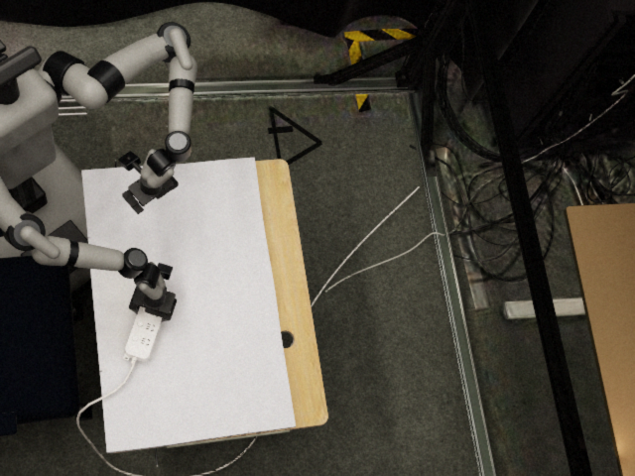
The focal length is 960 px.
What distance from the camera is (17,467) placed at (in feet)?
10.133

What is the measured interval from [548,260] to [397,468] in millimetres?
1002

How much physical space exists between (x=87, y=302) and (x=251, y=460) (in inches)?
30.57

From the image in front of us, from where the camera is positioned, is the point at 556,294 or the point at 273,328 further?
the point at 556,294

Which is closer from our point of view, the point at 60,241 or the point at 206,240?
the point at 60,241

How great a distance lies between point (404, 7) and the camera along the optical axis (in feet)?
12.608

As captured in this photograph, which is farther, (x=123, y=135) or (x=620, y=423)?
(x=123, y=135)

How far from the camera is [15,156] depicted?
8.118 feet

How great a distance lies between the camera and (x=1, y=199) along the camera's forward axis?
87.18 inches

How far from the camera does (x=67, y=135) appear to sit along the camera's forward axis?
3.515 m

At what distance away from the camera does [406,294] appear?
3.527 meters

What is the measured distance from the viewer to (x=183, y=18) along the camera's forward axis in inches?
148.35

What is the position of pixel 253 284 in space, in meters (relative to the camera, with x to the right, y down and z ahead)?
(-0.181, 0.131, 2.730)

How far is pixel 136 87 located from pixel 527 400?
182.7cm

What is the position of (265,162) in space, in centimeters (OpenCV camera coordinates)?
(-15.6, -22.7, 288.8)

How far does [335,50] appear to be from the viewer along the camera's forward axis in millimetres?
3838

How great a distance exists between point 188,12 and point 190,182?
1225mm
